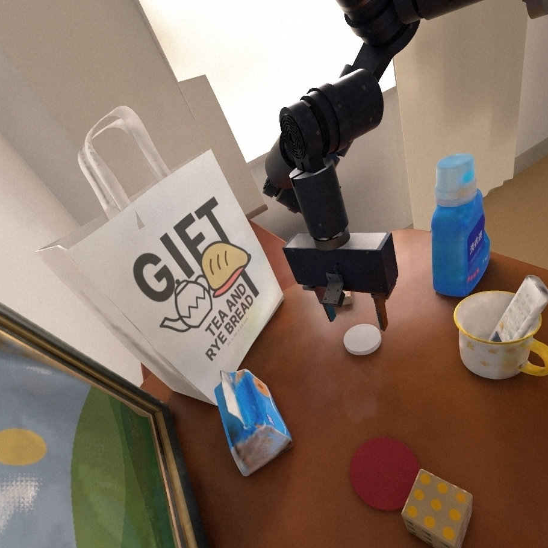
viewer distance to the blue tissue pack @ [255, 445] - 42.9 centimetres
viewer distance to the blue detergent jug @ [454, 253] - 52.2 centimetres
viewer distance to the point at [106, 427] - 44.9 centimetres
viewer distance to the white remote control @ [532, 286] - 37.5 centimetres
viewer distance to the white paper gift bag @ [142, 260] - 49.9 centimetres
